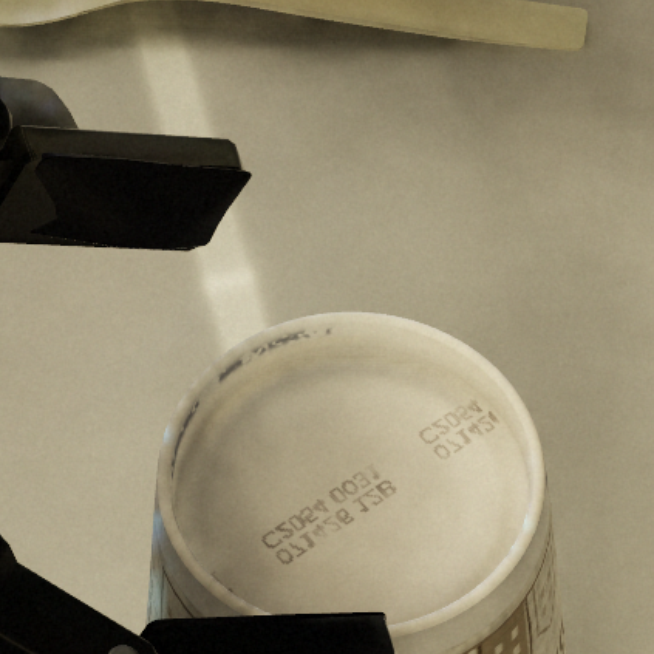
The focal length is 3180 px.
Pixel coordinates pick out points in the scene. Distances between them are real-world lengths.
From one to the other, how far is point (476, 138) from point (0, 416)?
0.117 meters

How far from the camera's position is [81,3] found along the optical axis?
2.232 feet

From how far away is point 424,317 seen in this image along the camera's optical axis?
0.644 m

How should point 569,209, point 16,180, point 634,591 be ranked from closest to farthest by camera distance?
point 16,180 < point 634,591 < point 569,209

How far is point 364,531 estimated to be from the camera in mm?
495

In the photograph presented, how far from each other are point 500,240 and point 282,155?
5.0 cm

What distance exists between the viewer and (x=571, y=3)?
686 mm

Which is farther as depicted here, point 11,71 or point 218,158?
point 11,71

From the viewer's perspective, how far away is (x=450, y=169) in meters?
0.663

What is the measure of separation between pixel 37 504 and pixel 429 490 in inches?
5.62

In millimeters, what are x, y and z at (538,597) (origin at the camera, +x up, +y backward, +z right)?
(-43, -499, 33)

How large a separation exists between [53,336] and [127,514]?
0.044 metres

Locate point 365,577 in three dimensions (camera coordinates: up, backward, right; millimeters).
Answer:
(-39, -491, 6)

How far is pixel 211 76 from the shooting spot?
0.678 metres

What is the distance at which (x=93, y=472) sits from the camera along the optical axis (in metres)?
0.626

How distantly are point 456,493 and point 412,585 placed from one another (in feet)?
0.059

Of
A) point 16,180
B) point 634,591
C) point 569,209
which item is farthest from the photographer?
point 569,209

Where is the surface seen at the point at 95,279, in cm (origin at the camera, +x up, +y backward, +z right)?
(1.0, -65.0, -4.7)

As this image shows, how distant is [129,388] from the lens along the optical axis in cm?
63.6

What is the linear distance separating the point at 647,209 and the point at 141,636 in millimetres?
250

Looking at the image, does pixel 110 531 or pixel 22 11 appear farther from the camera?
pixel 22 11

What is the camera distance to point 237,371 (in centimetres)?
50.7
